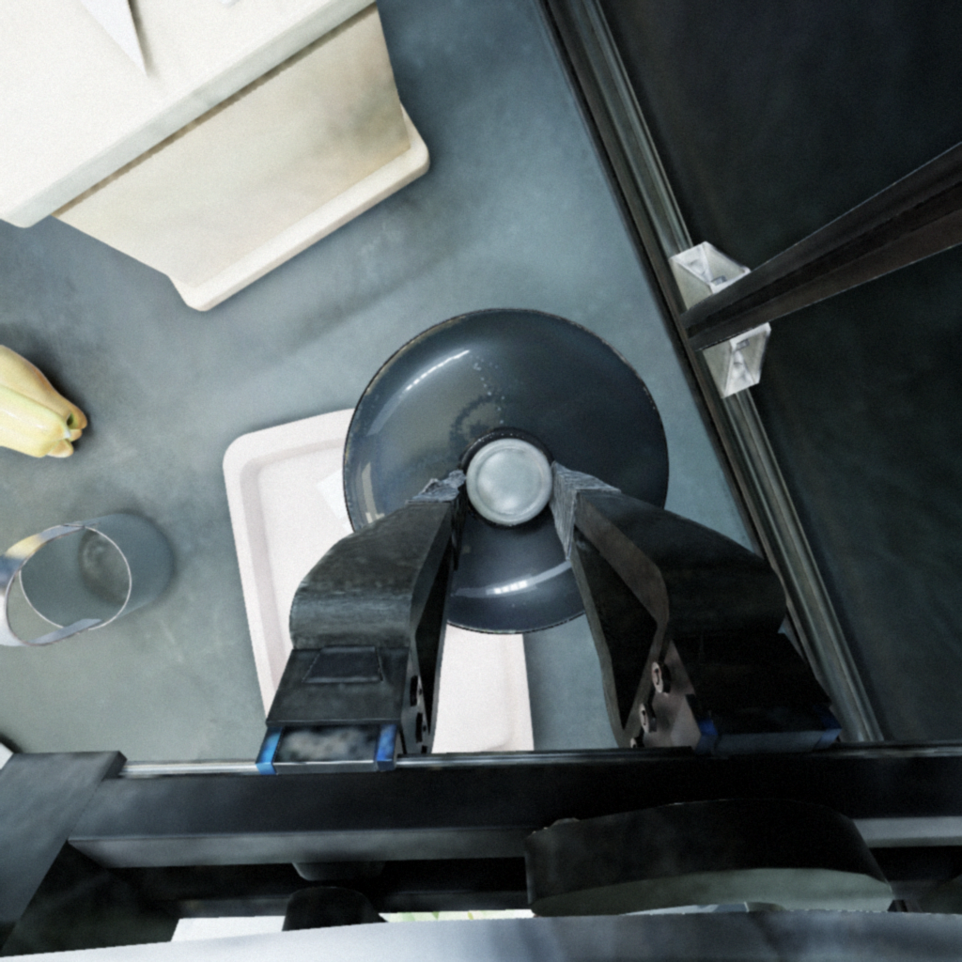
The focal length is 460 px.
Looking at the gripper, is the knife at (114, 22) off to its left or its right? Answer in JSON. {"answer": "left"}
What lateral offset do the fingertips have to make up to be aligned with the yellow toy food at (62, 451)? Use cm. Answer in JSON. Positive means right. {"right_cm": -23.4}
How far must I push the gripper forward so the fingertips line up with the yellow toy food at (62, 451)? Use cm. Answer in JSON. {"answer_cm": 9.6}
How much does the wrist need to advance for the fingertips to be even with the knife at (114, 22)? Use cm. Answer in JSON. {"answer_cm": 6.6}
